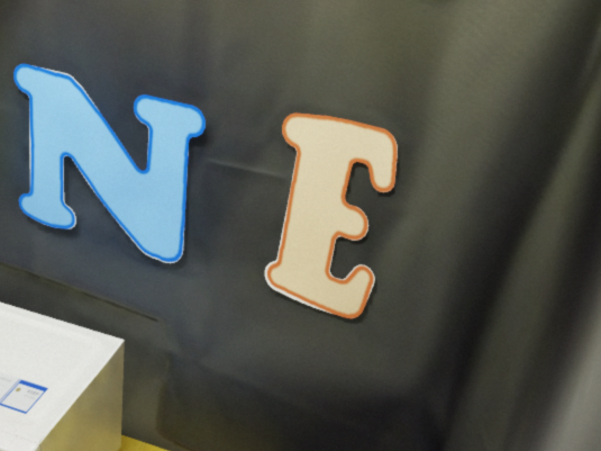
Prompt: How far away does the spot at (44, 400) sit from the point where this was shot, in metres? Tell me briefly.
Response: Somewhere near 1.41 meters.

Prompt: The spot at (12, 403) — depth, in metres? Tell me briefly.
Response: That's 1.40 meters.

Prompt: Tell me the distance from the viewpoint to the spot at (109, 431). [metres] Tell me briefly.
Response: 1.60 meters, roughly.

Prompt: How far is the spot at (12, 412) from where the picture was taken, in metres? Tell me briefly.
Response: Depth: 1.39 meters.

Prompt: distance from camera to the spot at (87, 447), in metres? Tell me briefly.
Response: Its depth is about 1.52 meters.

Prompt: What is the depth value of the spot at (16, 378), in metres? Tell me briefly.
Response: 1.45 meters, roughly.

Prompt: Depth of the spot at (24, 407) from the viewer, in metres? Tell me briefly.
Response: It's about 1.40 meters away.

